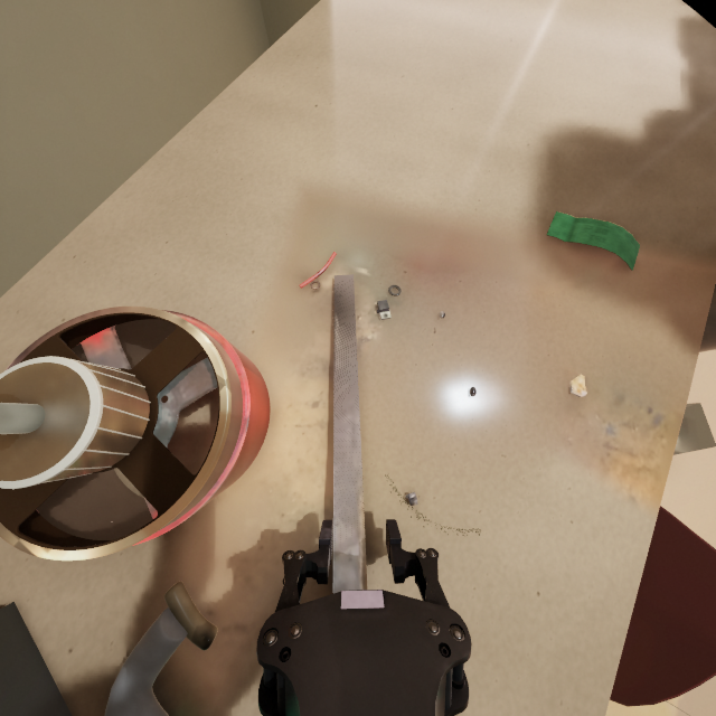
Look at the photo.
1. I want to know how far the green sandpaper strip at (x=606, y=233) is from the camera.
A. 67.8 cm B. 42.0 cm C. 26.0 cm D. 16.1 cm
C.
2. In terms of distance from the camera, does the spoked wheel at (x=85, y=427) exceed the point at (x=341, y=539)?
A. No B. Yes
A.
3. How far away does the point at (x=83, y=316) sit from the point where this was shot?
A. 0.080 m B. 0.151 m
B.
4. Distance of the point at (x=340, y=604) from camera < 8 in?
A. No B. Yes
B.
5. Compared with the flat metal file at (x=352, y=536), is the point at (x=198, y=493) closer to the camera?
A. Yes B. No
A.
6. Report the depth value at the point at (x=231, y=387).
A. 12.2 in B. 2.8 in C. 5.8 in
C.
